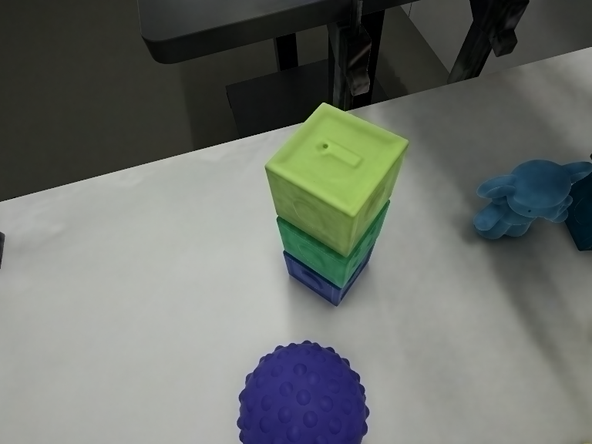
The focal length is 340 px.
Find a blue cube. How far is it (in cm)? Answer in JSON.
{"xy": [298, 267], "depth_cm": 27.4}
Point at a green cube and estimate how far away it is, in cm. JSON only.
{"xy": [311, 255], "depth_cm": 22.9}
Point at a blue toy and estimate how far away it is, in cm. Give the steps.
Position in the image: (529, 181)
Opposite edges: (522, 163), (540, 217)
Size in pixels = sqrt((540 - 522)**2 + (217 - 163)**2) = 57 px
True size ~ 4.4 cm
Depth = focal length * true size / size in pixels = 340 * 4.4 / 57 = 26.2 cm
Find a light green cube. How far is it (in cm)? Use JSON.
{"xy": [345, 149], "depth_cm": 17.2}
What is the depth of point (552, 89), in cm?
39.0
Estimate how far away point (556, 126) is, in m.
0.366
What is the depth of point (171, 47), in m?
0.327
